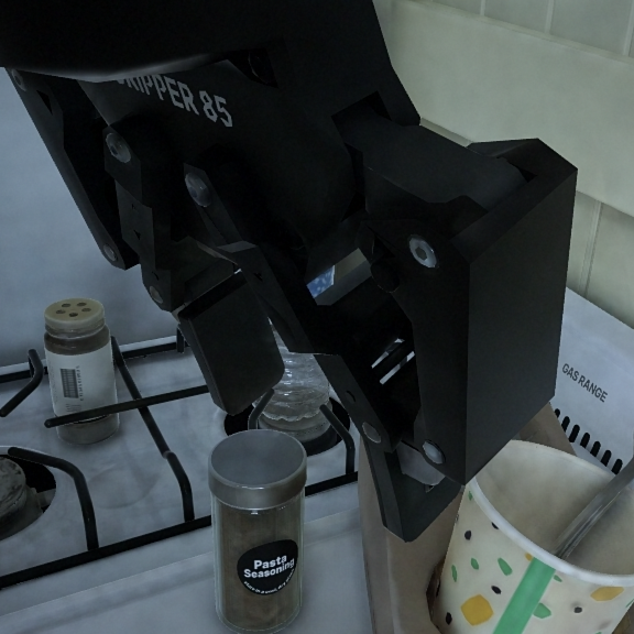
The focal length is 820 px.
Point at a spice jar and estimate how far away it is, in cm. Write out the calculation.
Pixel: (266, 563)
Edges: (213, 563), (303, 559)
Apparent size = √((303 − 213)² + (563 − 559)²) = 90 px
Actual size ≈ 4.2 cm
Distance = focal length × actual size / apparent size = 820 × 4.2 / 90 = 38.3 cm
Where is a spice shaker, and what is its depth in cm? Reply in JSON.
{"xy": [69, 354], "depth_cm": 58.3}
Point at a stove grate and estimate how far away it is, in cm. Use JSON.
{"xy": [78, 478], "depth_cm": 50.8}
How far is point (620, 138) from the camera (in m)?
0.57
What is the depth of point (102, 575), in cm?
47.8
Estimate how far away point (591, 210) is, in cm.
63.2
